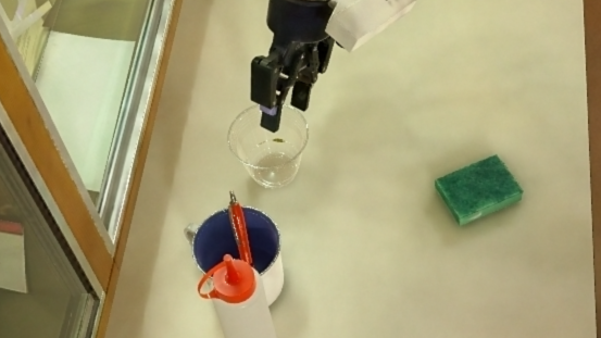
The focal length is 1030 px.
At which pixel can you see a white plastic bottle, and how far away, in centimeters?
(257, 330), 103.7 centimeters

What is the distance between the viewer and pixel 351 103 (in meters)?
1.312

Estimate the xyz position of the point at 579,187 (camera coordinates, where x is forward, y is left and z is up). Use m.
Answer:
(1.213, -0.321, -0.022)

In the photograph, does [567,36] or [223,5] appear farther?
[223,5]

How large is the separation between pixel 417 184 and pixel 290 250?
0.566 feet

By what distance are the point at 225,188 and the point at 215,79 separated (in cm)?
17.3

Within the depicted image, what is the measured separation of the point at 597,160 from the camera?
2.137m

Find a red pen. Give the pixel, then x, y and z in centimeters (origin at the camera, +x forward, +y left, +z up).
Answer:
(240, 235), at (112.5, 6.5, -7.3)

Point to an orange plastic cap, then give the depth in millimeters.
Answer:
(226, 277), 989 millimeters

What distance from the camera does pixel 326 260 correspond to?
1187mm

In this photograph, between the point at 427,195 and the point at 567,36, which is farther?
the point at 567,36

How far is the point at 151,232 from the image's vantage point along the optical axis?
48.40 inches

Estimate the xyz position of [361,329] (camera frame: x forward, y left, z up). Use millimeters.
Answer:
(1134, -67, -176)

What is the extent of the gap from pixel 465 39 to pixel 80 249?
2.007 feet

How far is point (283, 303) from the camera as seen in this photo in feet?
3.806

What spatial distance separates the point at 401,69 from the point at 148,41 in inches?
12.98

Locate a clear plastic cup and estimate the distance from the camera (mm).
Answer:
(268, 152), 1278 mm

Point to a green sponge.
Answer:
(468,192)

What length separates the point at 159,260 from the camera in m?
1.206

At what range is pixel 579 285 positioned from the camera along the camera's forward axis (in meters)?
1.143

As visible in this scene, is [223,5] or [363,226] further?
[223,5]

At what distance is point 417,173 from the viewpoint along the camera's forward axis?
1.244 m
